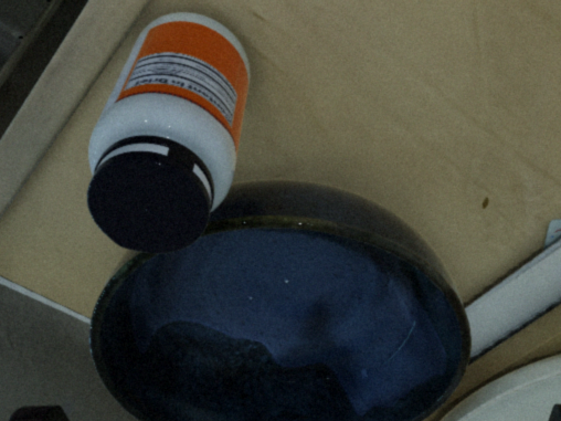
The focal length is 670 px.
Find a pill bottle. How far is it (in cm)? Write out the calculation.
Location: (167, 183)
Edges: (98, 120), (238, 144)
Apparent size = sqrt((238 - 98)^2 + (144 - 120)^2) = 142 px
Actual size ≈ 4.8 cm
Depth = focal length * actual size / apparent size = 670 * 4.8 / 142 = 22.6 cm
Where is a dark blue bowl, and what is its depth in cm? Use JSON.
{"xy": [371, 322], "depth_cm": 39.8}
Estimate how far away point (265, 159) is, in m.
0.332
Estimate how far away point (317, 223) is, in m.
0.275
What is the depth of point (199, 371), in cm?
39.3
